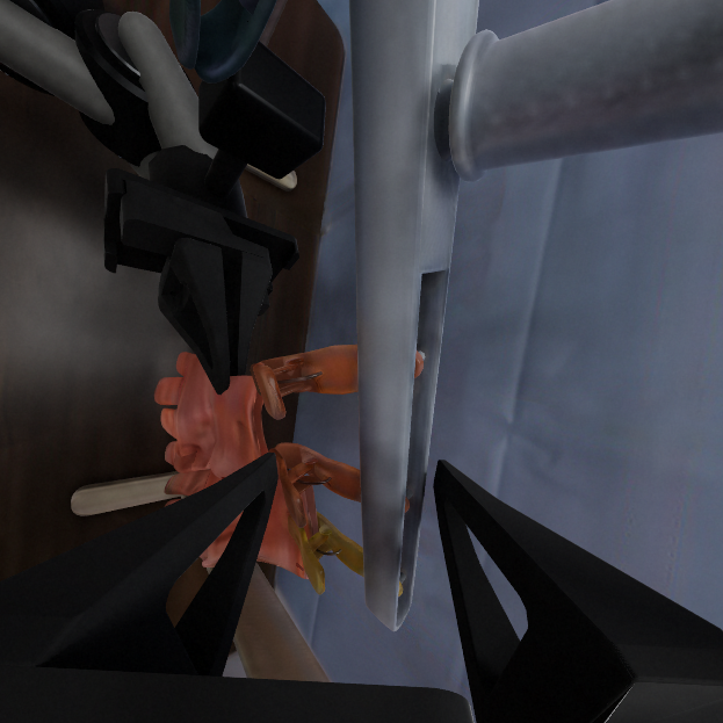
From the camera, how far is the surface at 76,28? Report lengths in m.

Estimated at 0.172 m.

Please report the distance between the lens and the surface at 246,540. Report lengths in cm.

It's roughly 8.5 cm from the lens.

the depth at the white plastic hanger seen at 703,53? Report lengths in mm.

The white plastic hanger seen at 703,53 sits about 37 mm away.

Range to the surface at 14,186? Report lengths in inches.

I'd estimate 10.6 in.

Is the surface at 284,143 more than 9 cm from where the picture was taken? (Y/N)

Y

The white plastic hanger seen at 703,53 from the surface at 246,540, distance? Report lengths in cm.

Around 13.0 cm.

